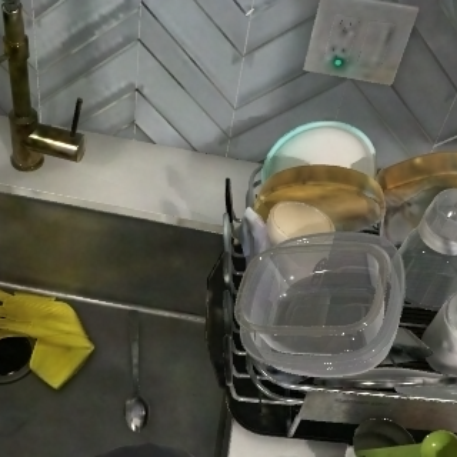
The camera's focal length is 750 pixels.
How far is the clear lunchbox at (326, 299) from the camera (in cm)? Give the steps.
True size: about 15.6 cm
Edges: (235, 299), (383, 299)
Size in the image = 383 - 235 = 148 px
Depth = focal length * true size / size in the image = 750 * 15.6 / 148 = 79.1 cm
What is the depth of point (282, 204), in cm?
90.7
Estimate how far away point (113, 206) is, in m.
1.096
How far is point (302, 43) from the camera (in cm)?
101.3
